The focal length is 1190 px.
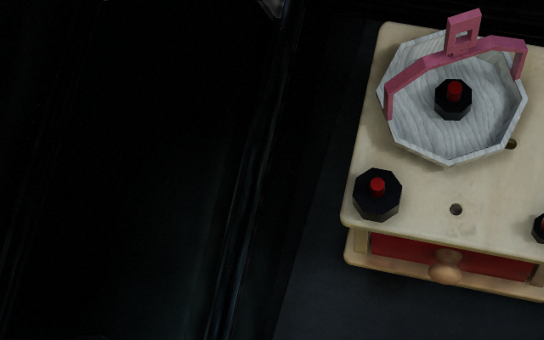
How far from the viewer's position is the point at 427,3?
93.1cm

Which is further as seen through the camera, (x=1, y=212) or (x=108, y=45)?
(x=108, y=45)

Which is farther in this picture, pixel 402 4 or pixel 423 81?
pixel 402 4

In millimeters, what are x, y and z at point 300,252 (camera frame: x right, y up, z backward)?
(21, -61, -886)

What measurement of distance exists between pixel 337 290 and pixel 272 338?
0.059 metres

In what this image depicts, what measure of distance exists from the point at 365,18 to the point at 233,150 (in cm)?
15.1

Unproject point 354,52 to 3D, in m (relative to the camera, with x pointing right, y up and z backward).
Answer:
(0.065, 0.093, -0.939)

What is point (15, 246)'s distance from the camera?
88.6 cm

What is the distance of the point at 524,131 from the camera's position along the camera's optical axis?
789 millimetres

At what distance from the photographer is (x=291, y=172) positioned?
2.986 feet

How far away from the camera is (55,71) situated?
0.931 meters

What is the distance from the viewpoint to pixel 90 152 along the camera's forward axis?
0.928 m

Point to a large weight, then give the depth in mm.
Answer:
(376,185), 750 mm

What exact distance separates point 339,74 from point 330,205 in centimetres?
10.8

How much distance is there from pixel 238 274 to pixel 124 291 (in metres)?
0.090

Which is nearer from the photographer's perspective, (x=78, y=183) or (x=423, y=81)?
(x=423, y=81)

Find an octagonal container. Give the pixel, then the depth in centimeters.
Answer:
(413, 124), 79.2 centimeters

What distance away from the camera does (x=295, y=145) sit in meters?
0.917

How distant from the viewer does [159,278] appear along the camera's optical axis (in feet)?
2.921
